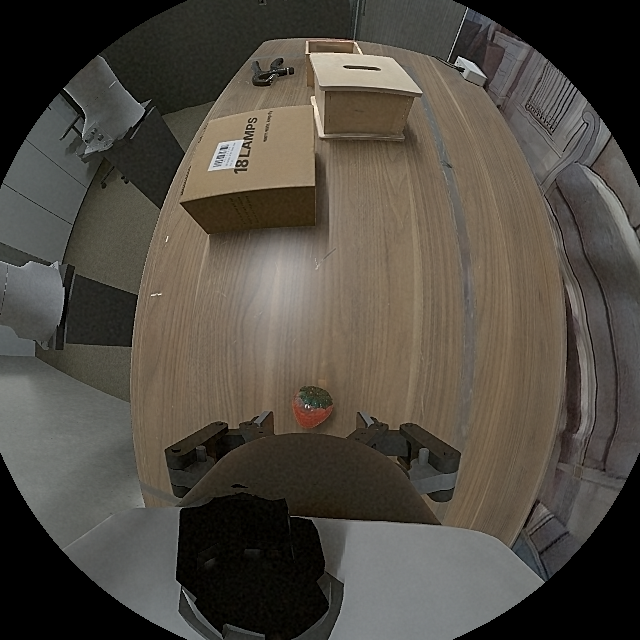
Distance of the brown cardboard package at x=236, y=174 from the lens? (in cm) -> Close to 21.0 cm.
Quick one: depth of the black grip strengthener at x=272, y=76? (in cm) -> About 32.7 cm.
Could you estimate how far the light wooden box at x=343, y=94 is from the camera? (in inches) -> Roughly 8.9 in from the viewpoint.
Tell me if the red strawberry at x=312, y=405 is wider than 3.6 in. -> No
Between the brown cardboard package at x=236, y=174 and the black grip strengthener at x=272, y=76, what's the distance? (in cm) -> It's about 41.0 cm.
